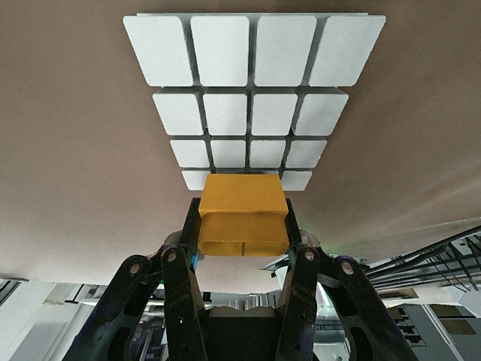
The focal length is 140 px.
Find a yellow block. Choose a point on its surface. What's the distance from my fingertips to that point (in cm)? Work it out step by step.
Where the fingertips would meet: pixel (243, 200), depth: about 12.7 cm
Yellow block: pixel (235, 214), depth: about 9.9 cm
Forward = object depth - fingertip depth = 9.9 - 12.7 = -2.8 cm
Right of the fingertips: about -0.6 cm
Down from the fingertips: about 0.6 cm
Straight-line distance = sqrt(forward^2 + right^2 + down^2) = sqrt((-2.8)^2 + (-0.6)^2 + 0.6^2) = 2.9 cm
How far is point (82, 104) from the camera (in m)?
0.118
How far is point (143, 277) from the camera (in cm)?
7.7
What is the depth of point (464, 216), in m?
0.229
